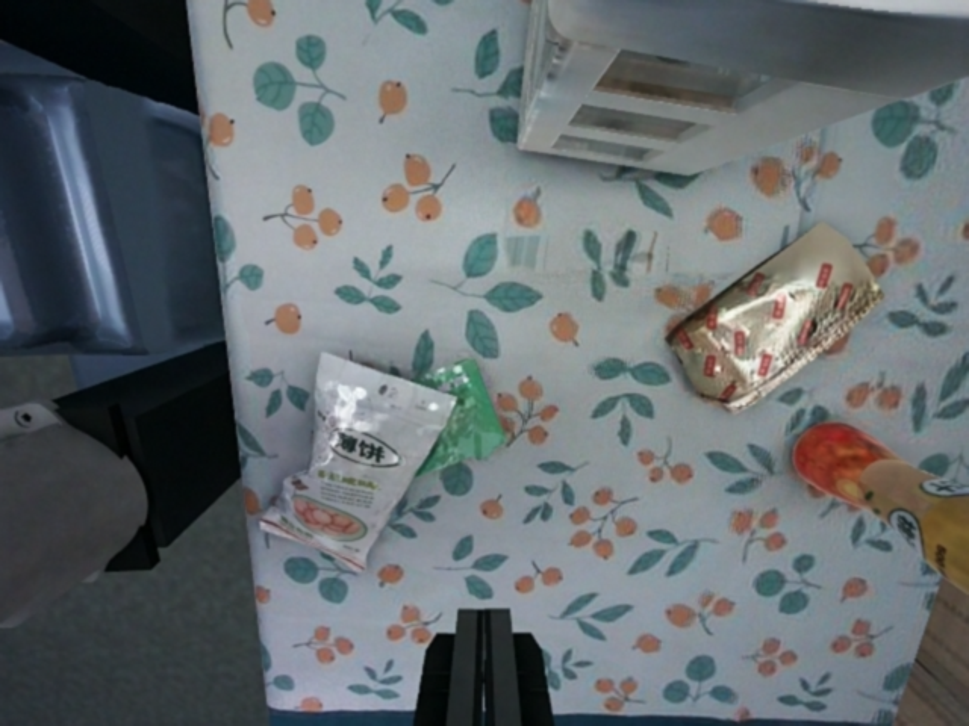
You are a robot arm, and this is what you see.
Prompt: Is the white snack bag located at (374, 416) inside 590 mm of the manipulator's finger tips?
Response: yes

Prompt: Is the gold snack package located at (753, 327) inside 100 mm of the manipulator's finger tips?
Response: no

Prompt: Is the surface at (586, 389) inside 750 mm of the manipulator's finger tips?
Response: yes

